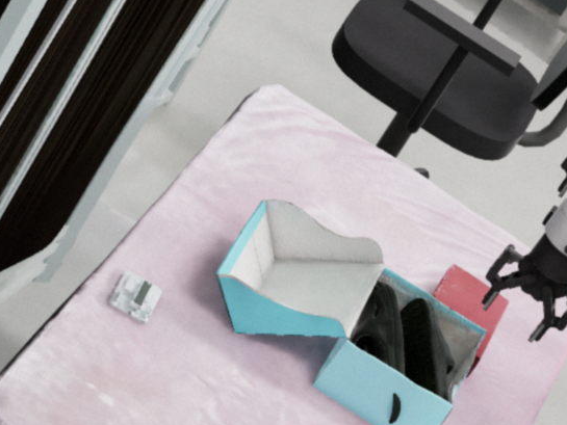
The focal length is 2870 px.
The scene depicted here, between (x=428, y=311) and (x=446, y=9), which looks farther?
(x=446, y=9)

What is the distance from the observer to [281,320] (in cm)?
437.6

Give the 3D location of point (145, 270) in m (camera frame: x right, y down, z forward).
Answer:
(-0.214, 0.090, 4.435)

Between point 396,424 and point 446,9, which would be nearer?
point 396,424

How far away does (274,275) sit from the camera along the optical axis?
4.595 meters

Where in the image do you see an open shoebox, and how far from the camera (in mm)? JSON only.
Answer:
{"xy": [263, 281], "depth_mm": 4580}

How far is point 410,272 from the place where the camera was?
15.916 ft

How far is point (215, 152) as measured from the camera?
4841mm

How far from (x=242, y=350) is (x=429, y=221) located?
735mm

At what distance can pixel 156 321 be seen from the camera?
433.7cm

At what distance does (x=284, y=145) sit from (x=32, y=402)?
43.16 inches

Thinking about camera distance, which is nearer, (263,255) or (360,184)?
(263,255)

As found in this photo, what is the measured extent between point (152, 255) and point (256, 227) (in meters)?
0.189

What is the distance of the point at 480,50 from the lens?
587.2 cm

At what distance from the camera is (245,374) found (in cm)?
434.1

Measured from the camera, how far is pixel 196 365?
4297 millimetres

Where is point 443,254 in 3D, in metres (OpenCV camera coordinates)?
(0.277, 0.072, 4.960)

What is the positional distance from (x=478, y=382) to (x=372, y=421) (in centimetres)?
32.4
